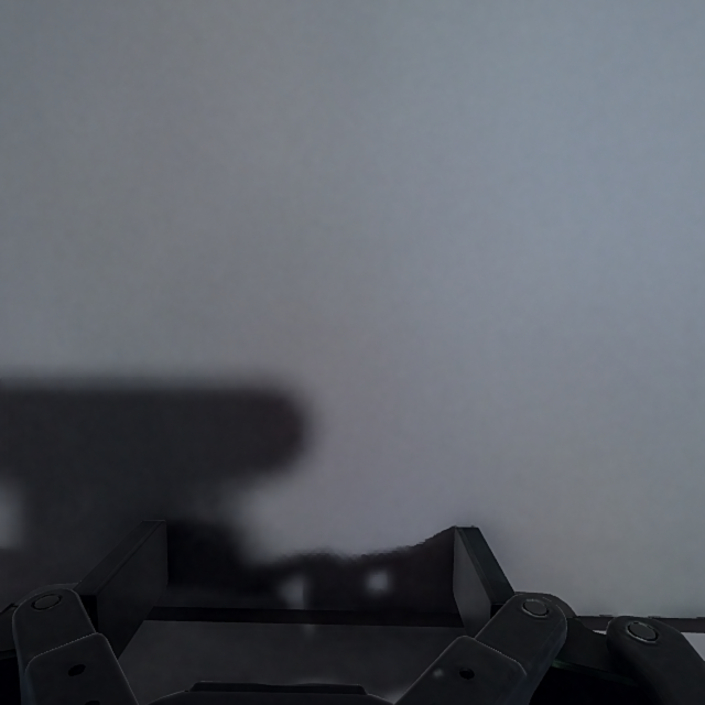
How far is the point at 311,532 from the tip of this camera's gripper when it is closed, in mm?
15

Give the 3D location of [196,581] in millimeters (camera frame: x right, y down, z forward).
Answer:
(-47, 69, 145)

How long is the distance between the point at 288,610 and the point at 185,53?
161 millimetres

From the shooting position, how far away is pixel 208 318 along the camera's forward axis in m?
0.136

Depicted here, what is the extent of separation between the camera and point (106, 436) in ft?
0.461

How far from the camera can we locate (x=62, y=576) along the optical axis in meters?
0.146

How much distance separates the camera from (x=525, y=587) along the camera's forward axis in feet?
0.475

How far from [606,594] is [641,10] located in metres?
0.164

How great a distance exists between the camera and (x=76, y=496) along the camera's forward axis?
5.62 inches

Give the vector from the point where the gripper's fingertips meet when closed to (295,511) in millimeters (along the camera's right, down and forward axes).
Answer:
(-5, -12, -14)

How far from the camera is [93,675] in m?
0.074

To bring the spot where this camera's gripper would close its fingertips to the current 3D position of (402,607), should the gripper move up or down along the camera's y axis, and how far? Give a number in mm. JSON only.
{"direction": "down", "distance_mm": 18}

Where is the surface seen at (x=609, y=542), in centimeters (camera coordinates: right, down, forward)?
(7.7, 5.7, 14.3)

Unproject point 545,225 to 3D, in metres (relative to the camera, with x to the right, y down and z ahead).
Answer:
(0.053, -0.035, 0.132)

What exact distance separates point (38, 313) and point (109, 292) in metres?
0.022

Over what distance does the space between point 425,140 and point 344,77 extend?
2.7 centimetres

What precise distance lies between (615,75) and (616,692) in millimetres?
144

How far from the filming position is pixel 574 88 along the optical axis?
128 mm

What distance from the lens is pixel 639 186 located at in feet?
0.430

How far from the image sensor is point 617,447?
140 mm

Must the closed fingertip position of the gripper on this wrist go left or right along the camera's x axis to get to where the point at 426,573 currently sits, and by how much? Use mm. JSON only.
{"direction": "right", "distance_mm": 35}

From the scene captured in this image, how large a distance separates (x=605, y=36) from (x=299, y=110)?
0.083 metres
